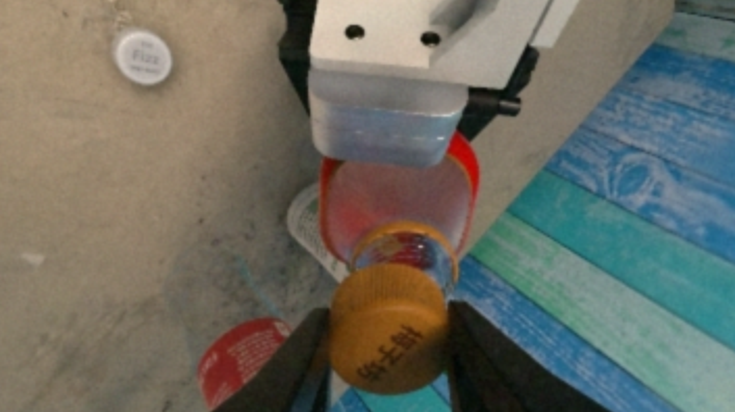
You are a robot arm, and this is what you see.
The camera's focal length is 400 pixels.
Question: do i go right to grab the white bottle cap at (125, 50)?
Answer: no

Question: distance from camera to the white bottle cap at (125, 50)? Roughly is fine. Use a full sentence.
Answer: The white bottle cap at (125, 50) has a depth from the camera of 23 centimetres.

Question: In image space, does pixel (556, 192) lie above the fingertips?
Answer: Yes.

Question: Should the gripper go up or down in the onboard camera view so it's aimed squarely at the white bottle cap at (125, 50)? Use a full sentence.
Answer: In this camera frame, the fingers aim at the white bottle cap at (125, 50) once they move up.

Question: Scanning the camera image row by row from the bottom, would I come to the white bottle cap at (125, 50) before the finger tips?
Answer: No.

